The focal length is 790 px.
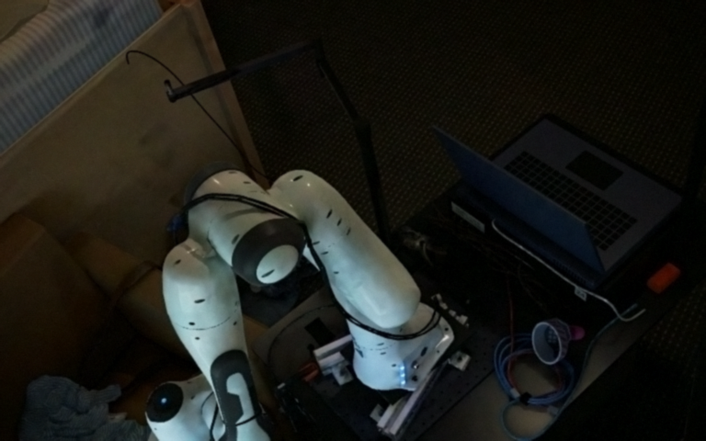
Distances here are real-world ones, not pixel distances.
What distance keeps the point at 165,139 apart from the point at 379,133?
3.329 ft

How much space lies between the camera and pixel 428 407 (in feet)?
5.39

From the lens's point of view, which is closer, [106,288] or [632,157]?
[106,288]

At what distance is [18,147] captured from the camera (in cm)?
200.8

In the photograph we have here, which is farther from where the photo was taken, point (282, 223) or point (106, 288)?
point (106, 288)

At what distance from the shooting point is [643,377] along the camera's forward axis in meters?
2.30

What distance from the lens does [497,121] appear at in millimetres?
3100

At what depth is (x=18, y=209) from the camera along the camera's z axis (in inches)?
81.79

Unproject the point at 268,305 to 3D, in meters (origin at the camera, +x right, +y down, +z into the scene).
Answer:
(-0.281, 0.284, 2.643)

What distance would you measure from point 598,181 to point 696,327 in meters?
0.92

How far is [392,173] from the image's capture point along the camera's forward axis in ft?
9.92

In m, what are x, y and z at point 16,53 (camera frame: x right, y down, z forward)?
(-0.820, -0.406, 1.928)

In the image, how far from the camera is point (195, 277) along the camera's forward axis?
1.12 metres

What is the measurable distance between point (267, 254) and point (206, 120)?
5.087ft

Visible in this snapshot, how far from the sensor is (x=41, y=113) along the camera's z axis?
203.2 centimetres

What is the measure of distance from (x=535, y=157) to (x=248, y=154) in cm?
116.3

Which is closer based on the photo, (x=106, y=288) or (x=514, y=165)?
(x=514, y=165)

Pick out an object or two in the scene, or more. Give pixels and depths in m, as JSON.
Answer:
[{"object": "laptop", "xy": [579, 212], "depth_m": 1.744}, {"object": "cup", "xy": [558, 336], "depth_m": 1.597}]
